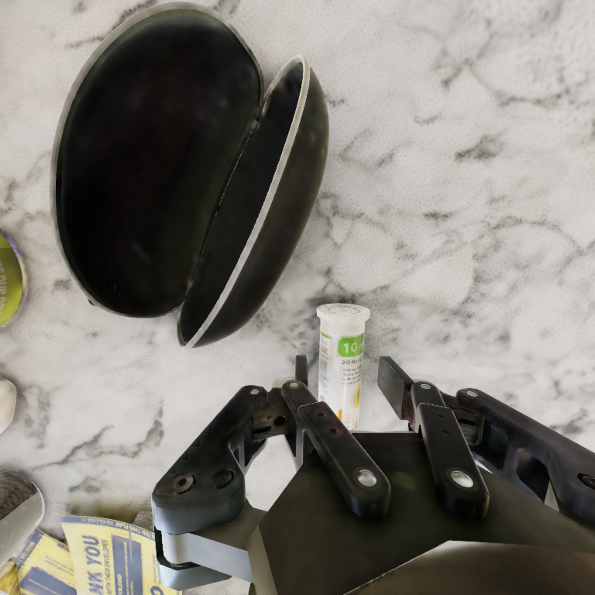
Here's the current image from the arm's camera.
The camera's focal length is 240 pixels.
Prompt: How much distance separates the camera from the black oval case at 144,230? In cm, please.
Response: 15.6 cm

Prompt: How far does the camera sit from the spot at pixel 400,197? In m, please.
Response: 0.163 m

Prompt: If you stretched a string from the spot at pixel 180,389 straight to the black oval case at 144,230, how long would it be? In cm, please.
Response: 11.6 cm

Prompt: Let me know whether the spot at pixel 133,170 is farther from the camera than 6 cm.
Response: yep

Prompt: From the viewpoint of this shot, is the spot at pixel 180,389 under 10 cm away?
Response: nope

